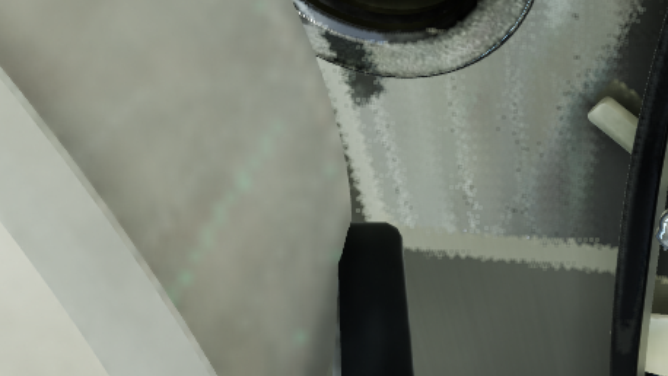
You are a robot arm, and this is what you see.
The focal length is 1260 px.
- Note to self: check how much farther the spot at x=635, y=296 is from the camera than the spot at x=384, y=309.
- About 281 millimetres.
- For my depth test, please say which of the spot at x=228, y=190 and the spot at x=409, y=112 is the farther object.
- The spot at x=409, y=112.
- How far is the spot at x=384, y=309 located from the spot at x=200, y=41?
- About 33 millimetres.
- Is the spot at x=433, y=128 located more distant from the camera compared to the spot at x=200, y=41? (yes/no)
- Yes.
